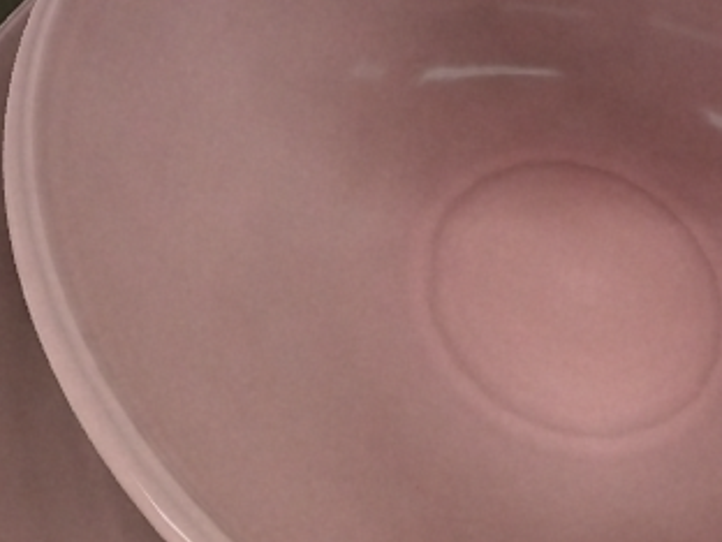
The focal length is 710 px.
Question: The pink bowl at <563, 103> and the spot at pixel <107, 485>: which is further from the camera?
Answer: the pink bowl at <563, 103>

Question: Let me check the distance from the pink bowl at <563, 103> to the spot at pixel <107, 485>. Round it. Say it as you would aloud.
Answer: nine centimetres

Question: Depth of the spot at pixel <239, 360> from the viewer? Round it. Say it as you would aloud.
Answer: seven centimetres

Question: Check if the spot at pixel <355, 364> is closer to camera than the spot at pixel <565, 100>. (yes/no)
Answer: yes

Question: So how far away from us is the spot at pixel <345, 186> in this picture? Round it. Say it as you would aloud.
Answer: ten centimetres

